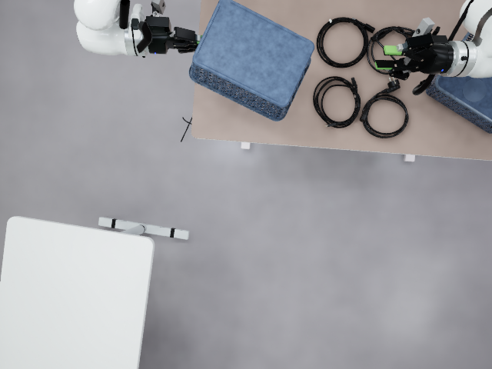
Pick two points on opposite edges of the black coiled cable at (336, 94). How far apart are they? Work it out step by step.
Actual size ≈ 18.1 cm
Opposite edges: (336, 76), (336, 128)
Size in the image = 128 - 76 = 52 px
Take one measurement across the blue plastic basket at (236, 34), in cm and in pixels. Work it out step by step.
Actual size ≈ 27.8 cm
Opposite edges: (202, 35), (300, 84)
Size in the image = √((300 - 202)² + (84 - 35)²) = 110 px
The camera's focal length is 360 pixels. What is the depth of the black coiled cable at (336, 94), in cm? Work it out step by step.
Depth = focal length × actual size / size in the image = 360 × 18.1 / 52 = 125.3 cm
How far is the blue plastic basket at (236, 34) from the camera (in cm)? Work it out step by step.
Depth = focal length × actual size / size in the image = 360 × 27.8 / 110 = 91.0 cm
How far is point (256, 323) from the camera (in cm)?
221.3
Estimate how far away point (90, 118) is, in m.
2.27
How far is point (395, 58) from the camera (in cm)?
122.7
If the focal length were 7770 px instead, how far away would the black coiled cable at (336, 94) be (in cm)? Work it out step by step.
Depth = focal length × actual size / size in the image = 7770 × 18.1 / 52 = 2704.6 cm
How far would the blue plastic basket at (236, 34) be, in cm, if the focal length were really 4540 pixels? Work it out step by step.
Depth = focal length × actual size / size in the image = 4540 × 27.8 / 110 = 1147.4 cm
